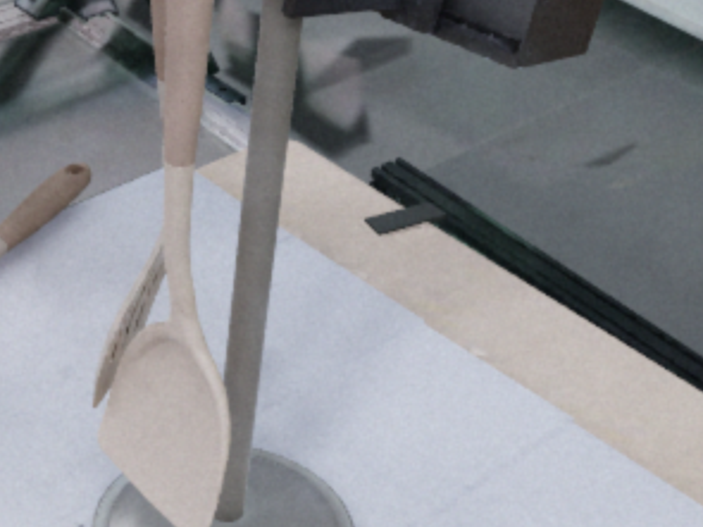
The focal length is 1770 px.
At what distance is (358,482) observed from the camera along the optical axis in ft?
3.427

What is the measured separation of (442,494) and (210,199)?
32.9 cm

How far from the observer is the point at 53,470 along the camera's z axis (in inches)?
40.26

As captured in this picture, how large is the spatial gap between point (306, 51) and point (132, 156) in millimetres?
425

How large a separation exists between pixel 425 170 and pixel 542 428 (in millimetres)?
1447

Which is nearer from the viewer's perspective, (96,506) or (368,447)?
(96,506)

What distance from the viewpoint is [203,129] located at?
2.562 m

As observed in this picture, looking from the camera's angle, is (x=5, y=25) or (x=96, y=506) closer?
(x=96, y=506)

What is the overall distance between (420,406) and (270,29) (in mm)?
369

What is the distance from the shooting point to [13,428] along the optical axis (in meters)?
1.049

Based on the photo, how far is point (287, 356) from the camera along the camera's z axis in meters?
1.134

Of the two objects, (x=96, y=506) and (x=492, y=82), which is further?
(x=492, y=82)

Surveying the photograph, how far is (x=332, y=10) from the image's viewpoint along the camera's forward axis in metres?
0.809

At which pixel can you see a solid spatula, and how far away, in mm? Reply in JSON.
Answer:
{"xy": [156, 432], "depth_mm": 911}

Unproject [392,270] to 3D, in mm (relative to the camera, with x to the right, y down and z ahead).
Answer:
(29, 5, 1259)

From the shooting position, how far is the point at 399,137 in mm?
2600

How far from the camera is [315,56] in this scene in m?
2.777

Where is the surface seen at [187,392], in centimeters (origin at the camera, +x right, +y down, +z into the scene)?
(-8.3, 6.5, 88.8)
